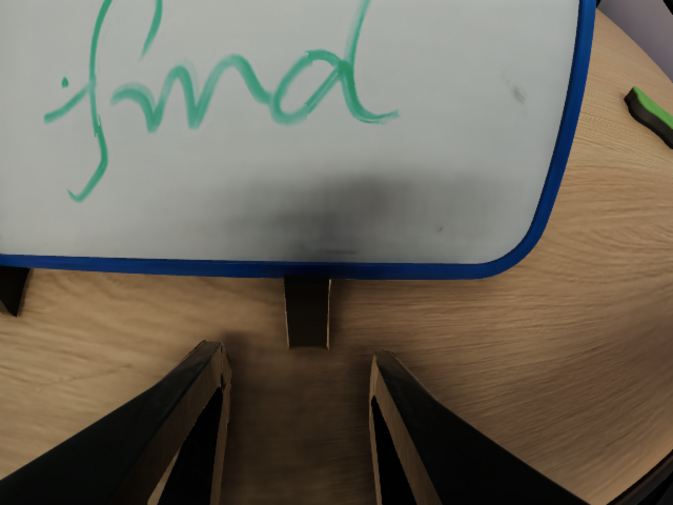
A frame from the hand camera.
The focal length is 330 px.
Q: Is the whiteboard stand at pixel (311, 322) or the green eraser at pixel (648, 118) the nearer one? Tell me briefly.
A: The whiteboard stand sits closer.
Q: Is the spot at (86, 374) or the spot at (392, 46) the nearer one? Tell me briefly.
A: The spot at (392, 46) sits closer.
Q: Is the spot at (155, 458) or the spot at (407, 237) the nearer one? Tell me briefly.
A: The spot at (155, 458) sits closer.
